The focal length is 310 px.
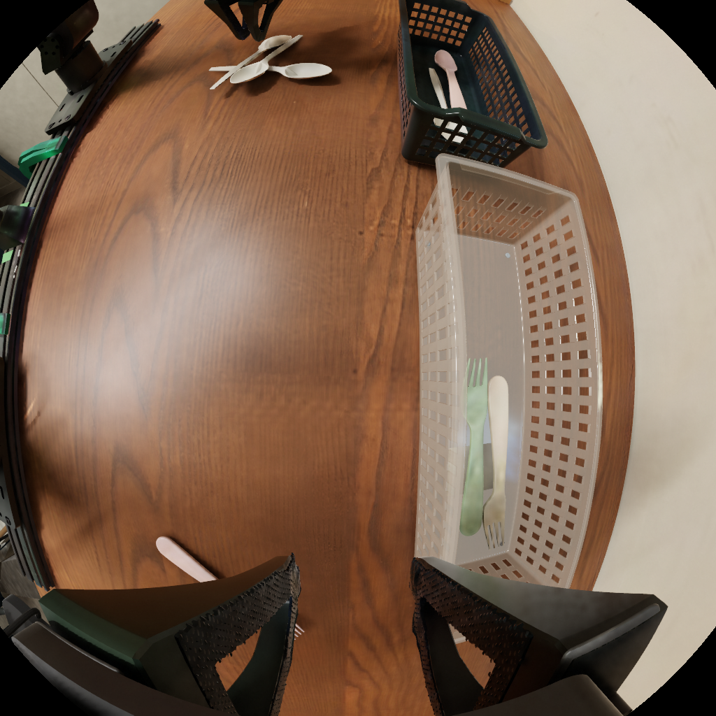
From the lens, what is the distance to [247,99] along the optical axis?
243 mm

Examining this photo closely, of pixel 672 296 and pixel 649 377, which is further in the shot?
pixel 649 377

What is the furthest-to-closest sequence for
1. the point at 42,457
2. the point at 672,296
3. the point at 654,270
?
the point at 654,270 > the point at 672,296 > the point at 42,457

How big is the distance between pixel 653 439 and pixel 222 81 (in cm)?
65.5

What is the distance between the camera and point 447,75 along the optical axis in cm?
25.9

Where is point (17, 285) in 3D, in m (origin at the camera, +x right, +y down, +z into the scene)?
(-0.380, -0.081, 0.183)

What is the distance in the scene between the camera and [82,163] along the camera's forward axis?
0.706ft

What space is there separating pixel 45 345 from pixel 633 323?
0.69 metres

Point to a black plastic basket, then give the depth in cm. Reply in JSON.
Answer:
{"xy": [424, 110], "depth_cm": 17.1}

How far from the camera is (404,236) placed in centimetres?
25.2

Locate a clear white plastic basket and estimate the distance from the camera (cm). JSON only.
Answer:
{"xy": [456, 292], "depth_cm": 15.5}

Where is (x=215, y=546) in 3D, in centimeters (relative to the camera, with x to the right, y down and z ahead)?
(-12.6, 16.7, 21.7)

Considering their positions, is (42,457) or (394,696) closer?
(42,457)

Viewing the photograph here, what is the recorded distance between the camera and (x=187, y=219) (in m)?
0.23

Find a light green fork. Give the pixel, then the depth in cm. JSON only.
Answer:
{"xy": [476, 442], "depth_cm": 23.3}

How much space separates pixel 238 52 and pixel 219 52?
0.03m

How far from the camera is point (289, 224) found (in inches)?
9.48

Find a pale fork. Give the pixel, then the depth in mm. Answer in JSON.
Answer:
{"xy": [495, 403], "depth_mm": 240}

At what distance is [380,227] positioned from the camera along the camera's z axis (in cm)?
25.0

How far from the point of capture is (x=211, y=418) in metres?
0.23

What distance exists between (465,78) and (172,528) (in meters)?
0.62

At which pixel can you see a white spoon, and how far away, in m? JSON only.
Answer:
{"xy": [263, 66], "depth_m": 0.234}
